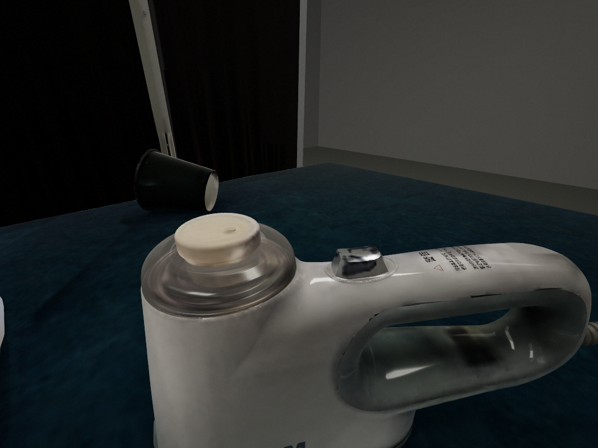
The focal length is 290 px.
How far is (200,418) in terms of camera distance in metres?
0.104

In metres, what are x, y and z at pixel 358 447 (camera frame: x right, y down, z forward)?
(0.026, 0.099, 0.128)

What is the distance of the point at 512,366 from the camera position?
0.439ft

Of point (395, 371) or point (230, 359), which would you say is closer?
point (230, 359)

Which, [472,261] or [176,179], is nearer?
[472,261]

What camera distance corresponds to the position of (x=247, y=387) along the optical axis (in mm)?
103

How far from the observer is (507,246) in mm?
132

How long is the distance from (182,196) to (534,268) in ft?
1.274

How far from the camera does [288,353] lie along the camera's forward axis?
0.103m

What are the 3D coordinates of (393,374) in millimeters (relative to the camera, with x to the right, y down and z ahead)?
(43, 69, 131)

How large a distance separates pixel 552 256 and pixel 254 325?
0.426 ft

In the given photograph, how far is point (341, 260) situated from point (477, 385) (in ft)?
0.289

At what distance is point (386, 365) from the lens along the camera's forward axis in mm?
135

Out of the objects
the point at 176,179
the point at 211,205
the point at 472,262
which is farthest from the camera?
the point at 211,205

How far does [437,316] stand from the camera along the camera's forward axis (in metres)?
0.116

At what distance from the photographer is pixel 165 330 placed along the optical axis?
0.094 meters

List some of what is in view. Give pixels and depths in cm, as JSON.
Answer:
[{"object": "white handheld steamer", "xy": [239, 337], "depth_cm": 9.6}, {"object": "black cup", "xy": [158, 178], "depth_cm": 39.5}]

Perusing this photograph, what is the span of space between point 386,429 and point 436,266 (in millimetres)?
76
